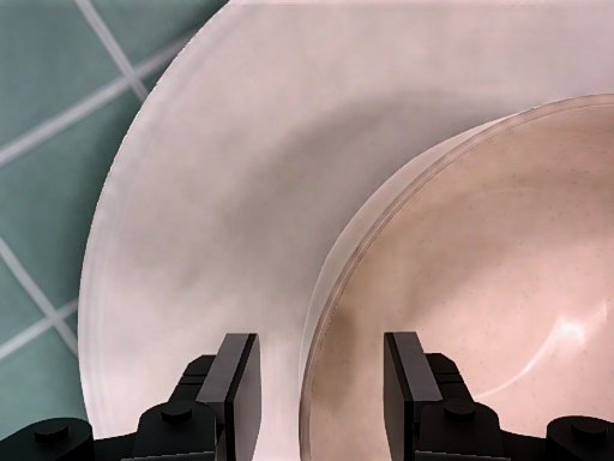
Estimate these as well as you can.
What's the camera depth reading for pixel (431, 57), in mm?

172

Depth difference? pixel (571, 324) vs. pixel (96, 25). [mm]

31

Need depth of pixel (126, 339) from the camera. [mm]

164

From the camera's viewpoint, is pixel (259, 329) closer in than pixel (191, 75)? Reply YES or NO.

NO.

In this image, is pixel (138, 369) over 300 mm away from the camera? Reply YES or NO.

NO.

